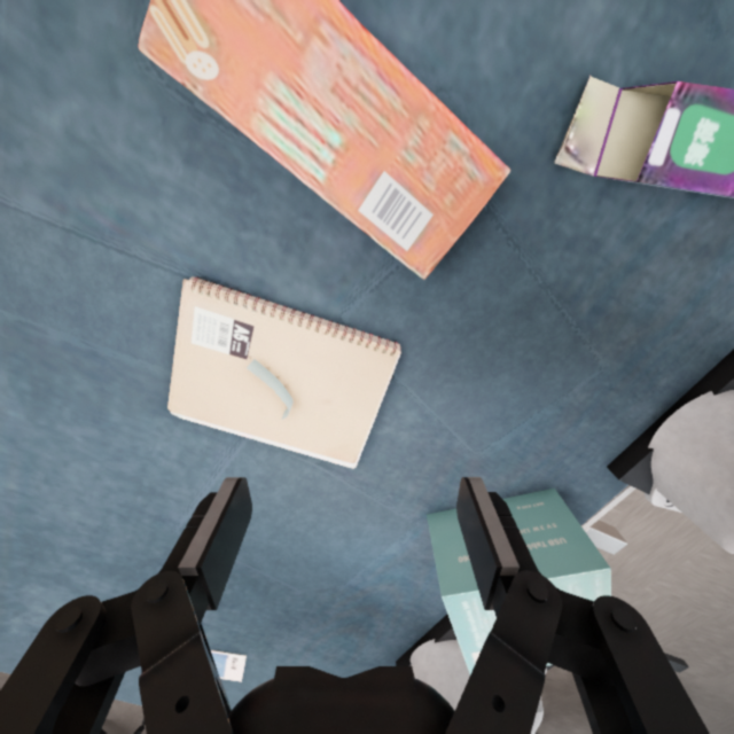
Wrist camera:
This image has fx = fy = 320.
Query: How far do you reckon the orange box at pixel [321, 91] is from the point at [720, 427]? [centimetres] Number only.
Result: 43.1
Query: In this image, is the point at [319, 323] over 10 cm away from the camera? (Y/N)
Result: Y
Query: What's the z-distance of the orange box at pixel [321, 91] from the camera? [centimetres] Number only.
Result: 19.9
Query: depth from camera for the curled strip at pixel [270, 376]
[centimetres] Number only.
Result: 31.7
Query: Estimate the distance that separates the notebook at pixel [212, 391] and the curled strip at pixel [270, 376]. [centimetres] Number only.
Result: 6.8
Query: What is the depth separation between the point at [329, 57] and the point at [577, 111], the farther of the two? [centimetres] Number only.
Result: 4.4
